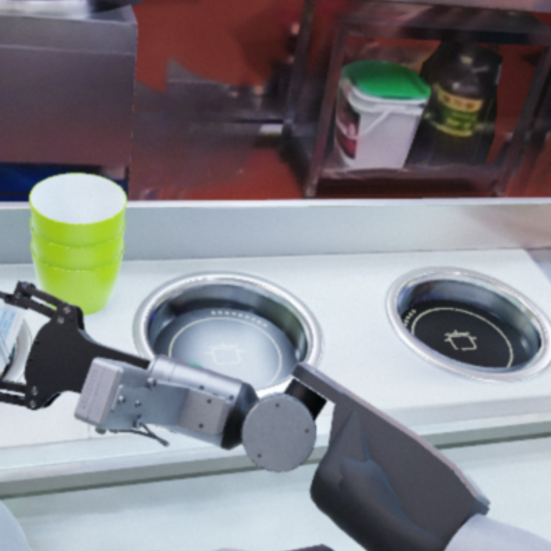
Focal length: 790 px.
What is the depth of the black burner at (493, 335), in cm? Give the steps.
Real size ≈ 23.6 cm
Edge pixels: (391, 284), (550, 364)
Size in pixels = √((550 − 391)² + (364 − 284)²) = 178 px
Depth = focal length × real size ÷ size in pixels = 790 × 23.6 ÷ 178 = 104.7 cm
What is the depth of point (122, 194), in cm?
93.7
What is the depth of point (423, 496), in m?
0.571
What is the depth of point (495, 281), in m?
1.165
